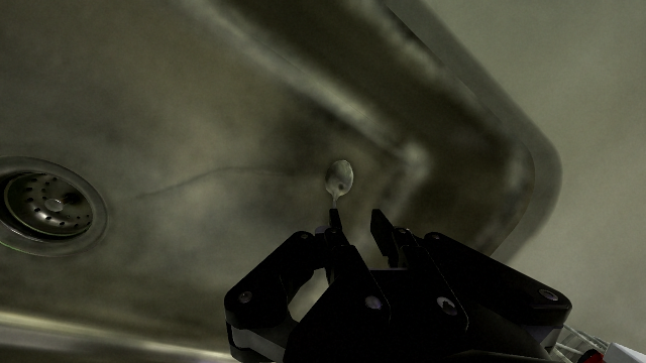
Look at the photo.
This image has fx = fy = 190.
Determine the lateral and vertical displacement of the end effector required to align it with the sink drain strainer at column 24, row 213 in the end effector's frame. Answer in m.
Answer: 0.366 m to the left / 0.017 m down
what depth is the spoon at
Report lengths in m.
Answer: 0.249 m
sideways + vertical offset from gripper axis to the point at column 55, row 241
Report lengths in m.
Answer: 0.336 m to the left / 0.050 m down
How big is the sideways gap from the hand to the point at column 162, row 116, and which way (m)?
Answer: 0.190 m to the left
